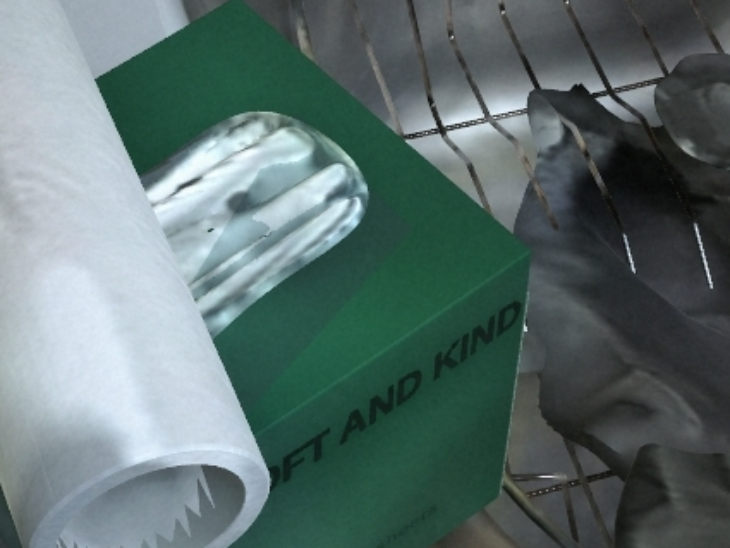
Which object has the greater depth, point (627, 88) or point (213, 232)? Answer: Point (627, 88).
At what distance from the camera does point (648, 277) appear? Answer in centimetres. Answer: 97.4 centimetres.
Is the distance from the camera to point (564, 129) smaller than the distance from the camera to point (150, 440)? Answer: No.
What's the range from the camera to point (574, 260)? Answer in centimetres. Answer: 95.2 centimetres.
